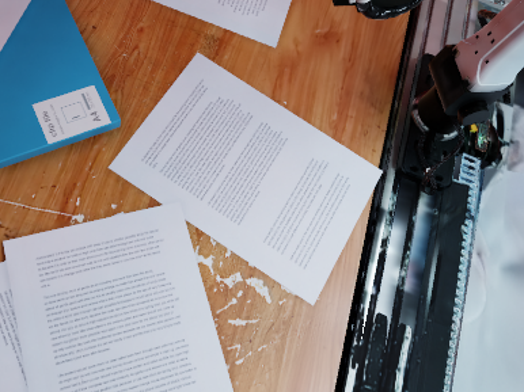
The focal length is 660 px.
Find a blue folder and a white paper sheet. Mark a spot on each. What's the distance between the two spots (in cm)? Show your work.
Blue folder: pixel (25, 99), depth ~ 80.7 cm
White paper sheet: pixel (181, 156), depth ~ 83.1 cm
Difference across the image ~ 20.4 cm
Depth difference = 83.1 - 80.7 = 2.4 cm
Total distance = sqrt(difference across the image**2 + depth difference**2) = sqrt(20.4**2 + 2.4**2) = 20.5 cm
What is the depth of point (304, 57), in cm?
93.8
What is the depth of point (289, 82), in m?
0.915
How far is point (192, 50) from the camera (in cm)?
90.8
